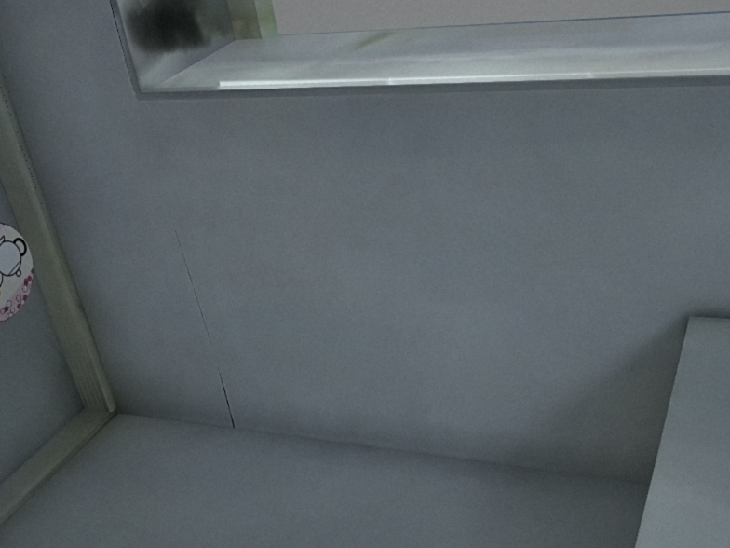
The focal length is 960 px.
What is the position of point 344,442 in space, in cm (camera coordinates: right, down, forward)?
(-2.5, 20.2, 116.0)

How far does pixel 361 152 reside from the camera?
96.2cm

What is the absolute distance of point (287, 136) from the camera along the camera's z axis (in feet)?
3.246

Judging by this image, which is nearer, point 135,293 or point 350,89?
point 350,89

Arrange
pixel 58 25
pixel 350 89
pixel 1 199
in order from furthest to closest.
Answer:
pixel 1 199, pixel 58 25, pixel 350 89

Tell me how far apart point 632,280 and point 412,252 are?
0.734ft

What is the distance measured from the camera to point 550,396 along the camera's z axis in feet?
3.292

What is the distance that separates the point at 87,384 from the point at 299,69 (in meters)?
0.538

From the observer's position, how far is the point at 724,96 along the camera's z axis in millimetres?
794

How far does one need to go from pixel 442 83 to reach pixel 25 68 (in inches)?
19.60

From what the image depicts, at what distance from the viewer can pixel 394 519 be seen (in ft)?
3.359

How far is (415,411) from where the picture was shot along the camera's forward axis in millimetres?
1090

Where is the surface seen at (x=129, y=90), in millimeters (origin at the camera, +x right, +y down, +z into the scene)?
(-252, -196, 1044)

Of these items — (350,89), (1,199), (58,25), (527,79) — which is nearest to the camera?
(527,79)

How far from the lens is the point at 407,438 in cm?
111.4

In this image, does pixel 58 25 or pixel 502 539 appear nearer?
pixel 502 539

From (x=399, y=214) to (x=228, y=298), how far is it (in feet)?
0.859

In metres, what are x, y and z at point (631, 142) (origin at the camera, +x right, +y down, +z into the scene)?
(0.236, -0.116, 0.844)

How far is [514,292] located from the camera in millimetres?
964

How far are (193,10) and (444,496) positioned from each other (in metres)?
0.612

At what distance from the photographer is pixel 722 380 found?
799 mm

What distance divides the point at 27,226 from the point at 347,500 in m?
0.510

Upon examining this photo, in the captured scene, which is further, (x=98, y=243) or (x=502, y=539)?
(x=98, y=243)
